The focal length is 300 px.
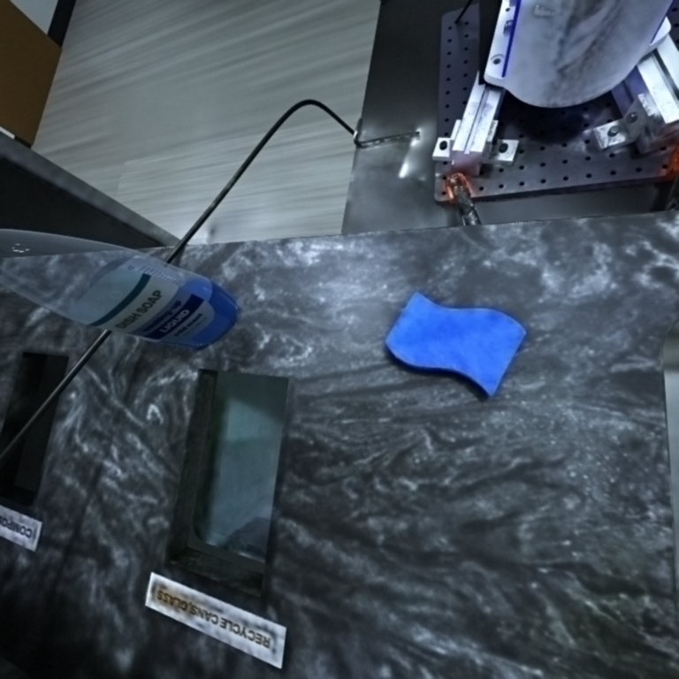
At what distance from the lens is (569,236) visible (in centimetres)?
28.4

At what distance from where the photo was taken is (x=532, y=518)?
0.25m

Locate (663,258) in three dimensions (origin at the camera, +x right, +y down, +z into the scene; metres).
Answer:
(0.282, -0.071, 0.258)

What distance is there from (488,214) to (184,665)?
672 mm

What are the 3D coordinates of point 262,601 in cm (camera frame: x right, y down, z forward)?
(-8.2, 27.6, 31.2)

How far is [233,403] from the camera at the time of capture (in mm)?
537

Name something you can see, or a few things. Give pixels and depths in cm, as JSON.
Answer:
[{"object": "blue sponge", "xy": [478, 340], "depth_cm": 27.3}]

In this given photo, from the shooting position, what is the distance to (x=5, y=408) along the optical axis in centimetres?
50.8

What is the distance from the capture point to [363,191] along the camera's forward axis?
50.1 cm

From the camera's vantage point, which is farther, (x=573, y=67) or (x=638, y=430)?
(x=573, y=67)

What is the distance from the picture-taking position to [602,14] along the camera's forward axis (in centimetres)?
28.2

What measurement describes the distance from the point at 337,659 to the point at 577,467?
28.3cm

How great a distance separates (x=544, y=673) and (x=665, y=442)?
206 mm

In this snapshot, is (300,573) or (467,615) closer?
(467,615)

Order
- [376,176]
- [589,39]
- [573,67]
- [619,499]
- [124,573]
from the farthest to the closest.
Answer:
[376,176] > [124,573] > [573,67] > [589,39] > [619,499]

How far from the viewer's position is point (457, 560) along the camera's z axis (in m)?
0.26

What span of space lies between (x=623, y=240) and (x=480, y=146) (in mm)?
217

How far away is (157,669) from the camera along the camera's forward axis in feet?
1.10
